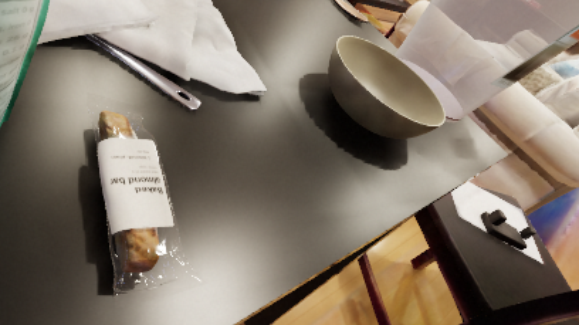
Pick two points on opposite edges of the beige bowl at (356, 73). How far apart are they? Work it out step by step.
Real size ≈ 14.5 cm
Edges: (330, 55), (431, 130)
Size in the image = √((431 − 330)² + (130 − 55)²) = 126 px
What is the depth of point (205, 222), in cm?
29.0
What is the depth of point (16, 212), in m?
0.23
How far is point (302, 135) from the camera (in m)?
0.43
